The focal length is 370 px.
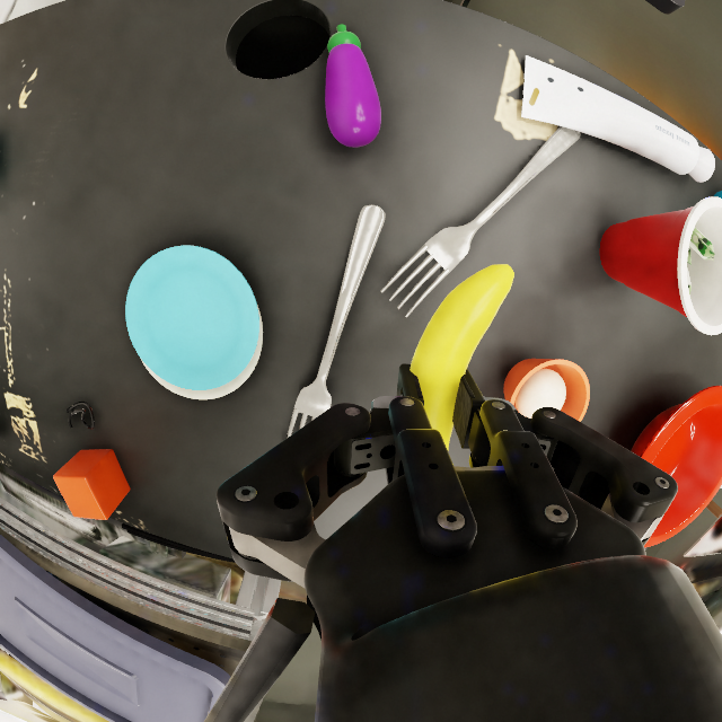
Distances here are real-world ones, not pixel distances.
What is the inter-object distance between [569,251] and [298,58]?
0.967ft

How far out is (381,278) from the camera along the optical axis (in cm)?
23.4

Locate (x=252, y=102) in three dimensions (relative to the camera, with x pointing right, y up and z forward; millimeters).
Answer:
(-71, 169, 195)

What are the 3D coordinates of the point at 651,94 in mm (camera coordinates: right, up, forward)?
(990, 909, 758)

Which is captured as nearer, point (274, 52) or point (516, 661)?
point (516, 661)

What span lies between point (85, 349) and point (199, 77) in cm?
22.3

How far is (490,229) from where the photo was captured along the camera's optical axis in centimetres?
22.5

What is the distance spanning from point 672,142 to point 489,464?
27.5 centimetres

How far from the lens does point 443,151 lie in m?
0.209

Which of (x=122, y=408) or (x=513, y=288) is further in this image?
(x=122, y=408)

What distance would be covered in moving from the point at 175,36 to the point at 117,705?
0.659 meters

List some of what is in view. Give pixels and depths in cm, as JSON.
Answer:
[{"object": "purple toy eggplant", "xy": [352, 71], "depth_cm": 16.8}, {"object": "red block", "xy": [91, 489], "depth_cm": 23.1}, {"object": "blue plate", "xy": [169, 298], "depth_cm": 22.5}, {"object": "fork", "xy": [372, 222], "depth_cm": 22.1}, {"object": "yellow toy banana", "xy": [445, 360], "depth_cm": 14.5}]

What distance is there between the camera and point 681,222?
0.137 m

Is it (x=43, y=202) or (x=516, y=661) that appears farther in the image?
(x=43, y=202)

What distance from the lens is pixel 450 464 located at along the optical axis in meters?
0.088

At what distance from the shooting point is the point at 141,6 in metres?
0.158

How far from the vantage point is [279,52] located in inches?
10.13

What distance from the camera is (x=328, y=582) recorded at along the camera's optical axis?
6.3 cm
